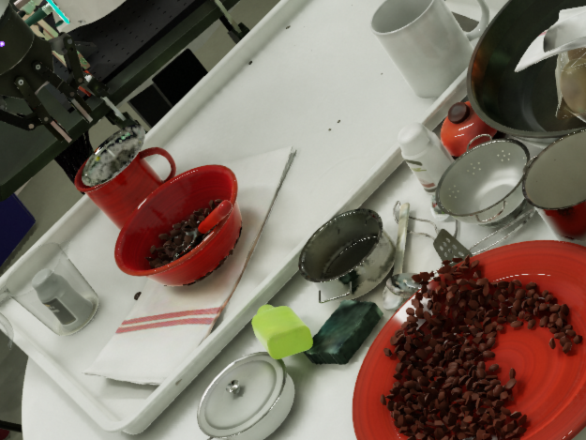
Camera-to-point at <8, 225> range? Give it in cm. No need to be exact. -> 348
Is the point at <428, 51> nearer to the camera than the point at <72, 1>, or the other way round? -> point at <428, 51>
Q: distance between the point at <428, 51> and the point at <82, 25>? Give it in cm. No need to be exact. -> 75
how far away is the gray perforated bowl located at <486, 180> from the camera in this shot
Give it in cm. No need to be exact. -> 135
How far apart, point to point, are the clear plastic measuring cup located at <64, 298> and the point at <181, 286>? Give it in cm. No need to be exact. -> 14
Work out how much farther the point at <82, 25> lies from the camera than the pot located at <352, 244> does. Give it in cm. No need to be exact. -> 65
